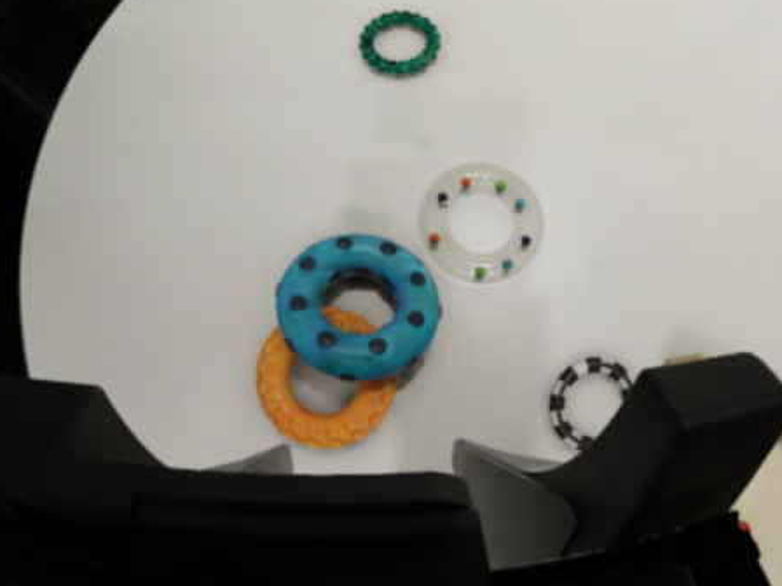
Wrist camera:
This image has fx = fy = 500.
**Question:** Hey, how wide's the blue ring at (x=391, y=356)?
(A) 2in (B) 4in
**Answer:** B

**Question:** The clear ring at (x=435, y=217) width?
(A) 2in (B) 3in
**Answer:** B

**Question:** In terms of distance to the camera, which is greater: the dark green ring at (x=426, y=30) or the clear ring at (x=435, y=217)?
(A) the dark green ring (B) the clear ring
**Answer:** A

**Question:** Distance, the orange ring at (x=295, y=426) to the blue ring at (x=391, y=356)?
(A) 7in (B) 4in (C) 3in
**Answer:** C

